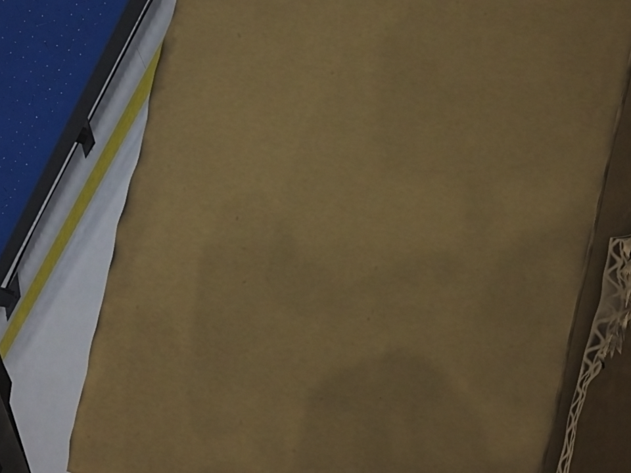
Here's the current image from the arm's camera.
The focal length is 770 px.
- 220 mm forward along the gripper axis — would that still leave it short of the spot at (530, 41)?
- no
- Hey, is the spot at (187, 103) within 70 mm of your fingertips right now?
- no
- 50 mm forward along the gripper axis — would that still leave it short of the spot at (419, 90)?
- yes
